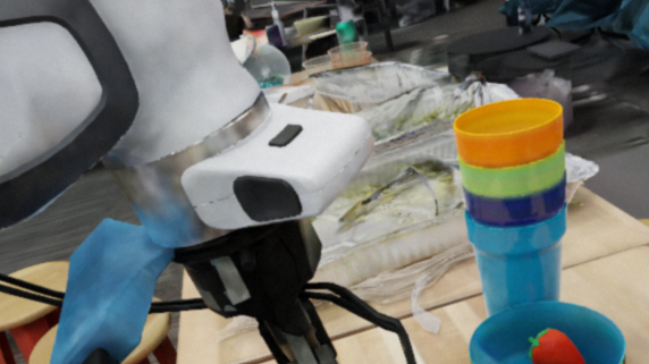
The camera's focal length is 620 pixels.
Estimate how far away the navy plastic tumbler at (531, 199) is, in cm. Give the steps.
True span ≈ 8.3 cm
Endpoints: (467, 211), (567, 193)
Span in pixels = sqrt((567 - 467)^2 + (211 - 193)^2) = 102 px
Distance from the camera = focal length * true span / span in pixels = 620 * 8.3 / 102 = 50.5 cm
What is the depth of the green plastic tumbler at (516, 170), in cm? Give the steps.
True span ≈ 8.4 cm
Endpoints: (462, 179), (564, 163)
Span in pixels = sqrt((564 - 462)^2 + (179 - 163)^2) = 103 px
Distance from the camera = focal length * true span / span in pixels = 620 * 8.4 / 103 = 50.6 cm
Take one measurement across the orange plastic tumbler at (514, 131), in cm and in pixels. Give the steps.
True span ≈ 8.4 cm
Endpoints: (456, 142), (562, 124)
Span in pixels = sqrt((562 - 456)^2 + (142 - 124)^2) = 108 px
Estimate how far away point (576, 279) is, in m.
0.697
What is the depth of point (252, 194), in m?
0.282
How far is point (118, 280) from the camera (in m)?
0.296
